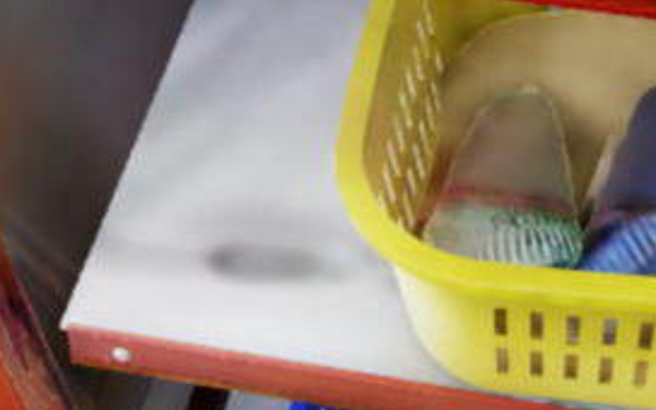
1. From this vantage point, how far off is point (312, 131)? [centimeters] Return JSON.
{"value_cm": 84.9}
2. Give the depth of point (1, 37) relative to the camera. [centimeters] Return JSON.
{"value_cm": 88.5}
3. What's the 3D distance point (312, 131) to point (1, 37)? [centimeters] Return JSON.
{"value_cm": 18.6}
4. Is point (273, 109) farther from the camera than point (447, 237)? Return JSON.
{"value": true}
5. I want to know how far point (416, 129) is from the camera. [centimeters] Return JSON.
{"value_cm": 77.2}
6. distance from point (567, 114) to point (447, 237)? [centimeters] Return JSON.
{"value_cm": 14.1}
